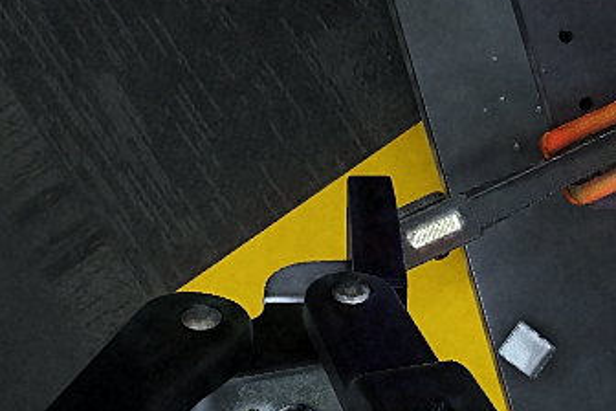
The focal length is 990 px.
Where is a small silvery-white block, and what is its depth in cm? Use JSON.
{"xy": [521, 355], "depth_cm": 35.5}
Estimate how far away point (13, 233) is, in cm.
110.7
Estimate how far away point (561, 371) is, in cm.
35.9
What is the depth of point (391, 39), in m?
1.115
